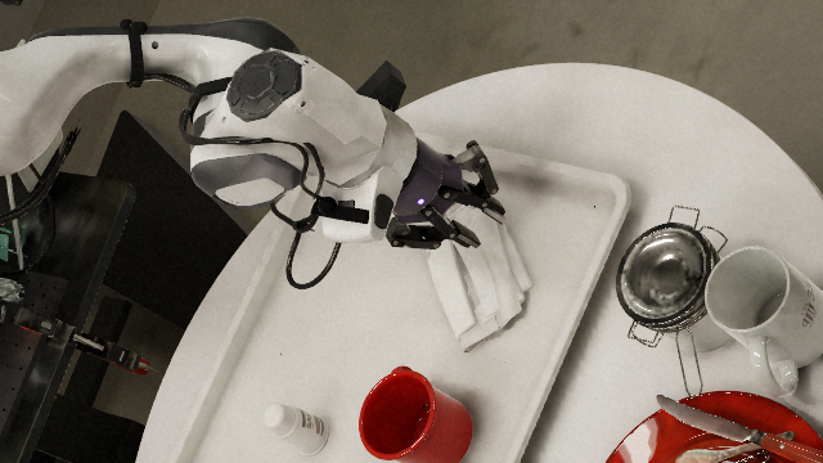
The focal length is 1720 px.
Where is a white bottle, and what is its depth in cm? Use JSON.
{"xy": [315, 430], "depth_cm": 181.3}
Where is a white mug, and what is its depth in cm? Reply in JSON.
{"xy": [777, 305], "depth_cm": 156.5}
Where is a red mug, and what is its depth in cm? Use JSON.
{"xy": [404, 432], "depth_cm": 175.1}
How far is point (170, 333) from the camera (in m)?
3.169
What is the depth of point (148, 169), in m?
3.251
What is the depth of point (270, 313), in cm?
195.4
